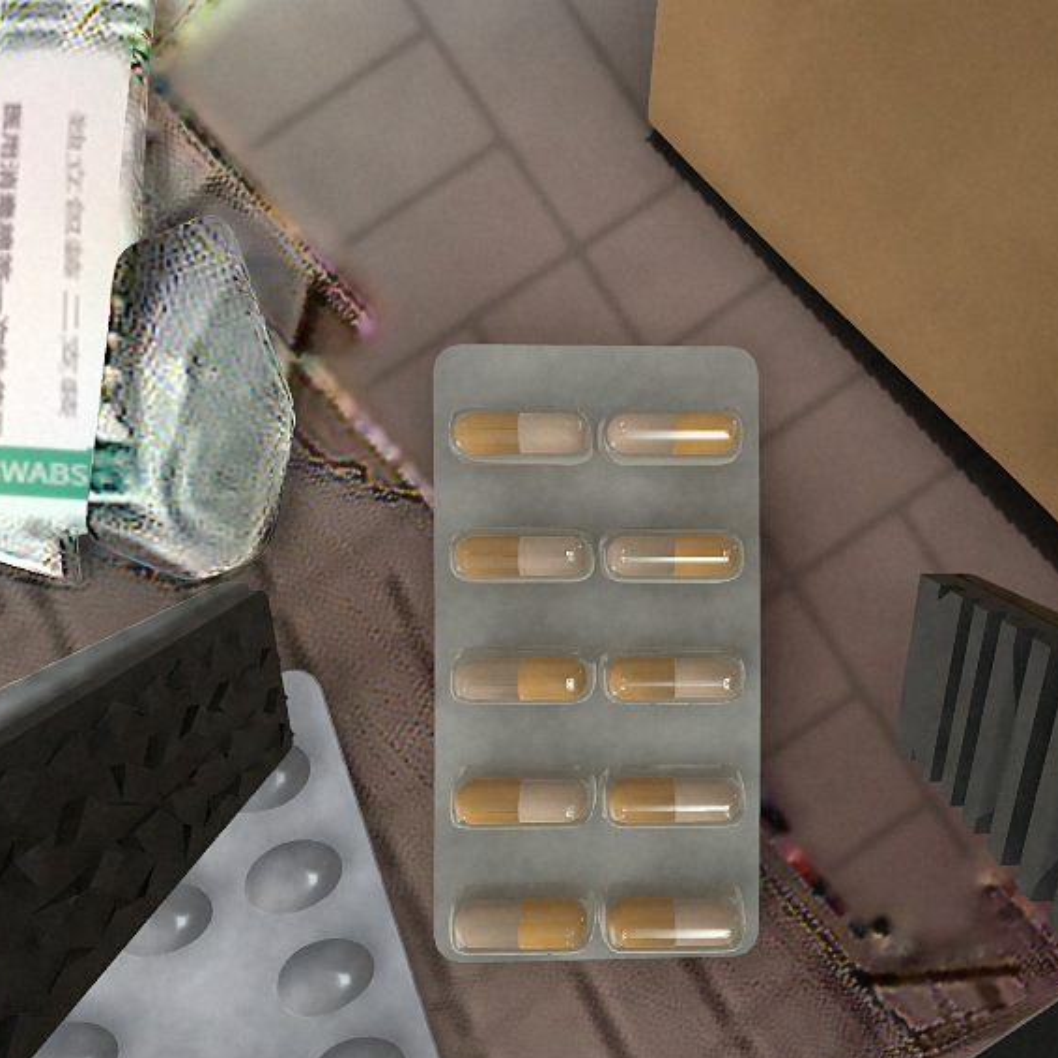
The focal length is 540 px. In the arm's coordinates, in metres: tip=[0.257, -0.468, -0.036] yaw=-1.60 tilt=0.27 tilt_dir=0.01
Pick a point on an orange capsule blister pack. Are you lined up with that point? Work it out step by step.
Orange capsule blister pack: pixel (610, 857)
Going straight down, the gripper lands at: (603, 634)
Error right in the picture ≈ 0.001 m
Error up in the picture ≈ -0.038 m
Picture right, in the arm's axes = (cos(yaw), sin(yaw)) = (cos(-1.60), sin(-1.60)) = (-0.029, -1.000)
Picture up, in the arm's axes = (-sin(yaw), cos(yaw)) = (1.000, -0.029)
Move = error right · picture right + error up · picture up = 0.001 · (-0.029, -1.000) + (-0.038) · (1.000, -0.029) = (-0.038, 0.000) m
Target = tip + move = (0.257, -0.468) + (-0.038, 0.000) = (0.219, -0.468) m
Length of the move = √((-0.038)² + 0.000²) = 0.038 m
Lined up (within 0.02 m)? 0.038 ≥ 0.02, so no
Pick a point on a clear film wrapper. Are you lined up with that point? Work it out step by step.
Clear film wrapper: pixel (189, 365)
Going straight down, the gripper lands at: (603, 634)
Error right in the picture ≈ -0.066 m
Error up in the picture ≈ 0.044 m
Picture right, in the arm's axes = (cos(yaw), sin(yaw)) = (cos(-1.60), sin(-1.60)) = (-0.029, -1.000)
Picture up, in the arm's axes = (-sin(yaw), cos(yaw)) = (1.000, -0.029)
Move = error right · picture right + error up · picture up = -0.066 · (-0.029, -1.000) + 0.044 · (1.000, -0.029) = (0.046, 0.065) m
Target = tip + move = (0.257, -0.468) + (0.046, 0.065) = (0.303, -0.403) m
Length of the move = √(0.046² + 0.065²) = 0.080 m
Lined up (within 0.02 m)? 0.080 ≥ 0.02, so no
